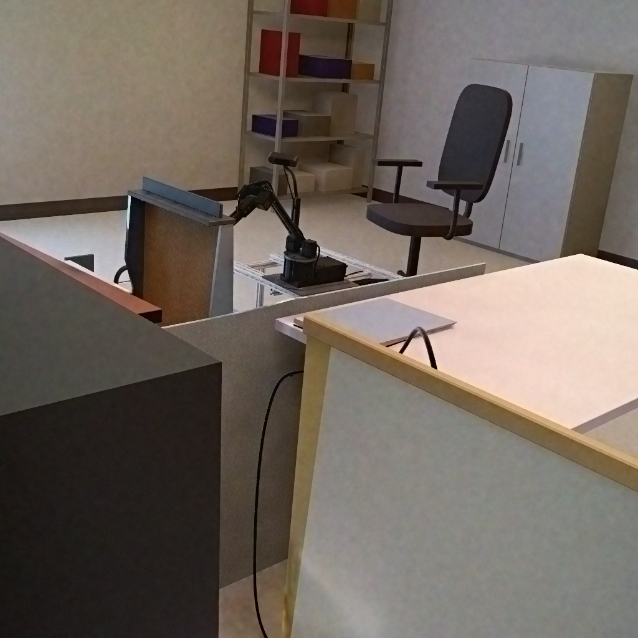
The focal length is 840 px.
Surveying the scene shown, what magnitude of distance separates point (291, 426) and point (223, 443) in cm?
20.4

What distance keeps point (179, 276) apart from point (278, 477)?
557mm

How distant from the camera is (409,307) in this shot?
2019 millimetres

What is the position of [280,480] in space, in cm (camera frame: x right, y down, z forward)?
(-9.6, 40.4, 211.6)

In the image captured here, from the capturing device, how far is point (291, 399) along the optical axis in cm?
205.1

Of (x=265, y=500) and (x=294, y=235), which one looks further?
(x=294, y=235)

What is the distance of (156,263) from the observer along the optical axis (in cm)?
214.6

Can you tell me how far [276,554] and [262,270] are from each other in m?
0.98

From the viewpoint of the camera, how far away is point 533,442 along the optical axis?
859mm

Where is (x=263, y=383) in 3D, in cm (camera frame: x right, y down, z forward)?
(-12.9, 15.1, 197.3)

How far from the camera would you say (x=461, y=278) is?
236.3cm

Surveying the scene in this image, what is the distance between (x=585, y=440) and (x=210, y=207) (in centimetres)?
127.7

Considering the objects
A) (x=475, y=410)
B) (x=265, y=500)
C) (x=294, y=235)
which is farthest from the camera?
(x=294, y=235)

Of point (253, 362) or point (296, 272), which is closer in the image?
point (253, 362)

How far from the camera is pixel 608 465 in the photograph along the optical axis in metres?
0.80

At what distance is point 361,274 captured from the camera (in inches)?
108.24

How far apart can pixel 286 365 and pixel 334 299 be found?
0.650ft

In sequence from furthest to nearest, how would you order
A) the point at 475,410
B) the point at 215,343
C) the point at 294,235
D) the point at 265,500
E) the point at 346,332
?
1. the point at 294,235
2. the point at 265,500
3. the point at 215,343
4. the point at 346,332
5. the point at 475,410

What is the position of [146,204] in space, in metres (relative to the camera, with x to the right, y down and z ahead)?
(-0.436, -0.291, 2.133)

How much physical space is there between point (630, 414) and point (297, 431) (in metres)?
1.75

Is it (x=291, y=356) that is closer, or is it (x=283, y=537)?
(x=291, y=356)

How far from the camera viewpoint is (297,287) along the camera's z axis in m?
2.44

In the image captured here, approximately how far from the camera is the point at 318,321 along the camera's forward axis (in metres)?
1.07
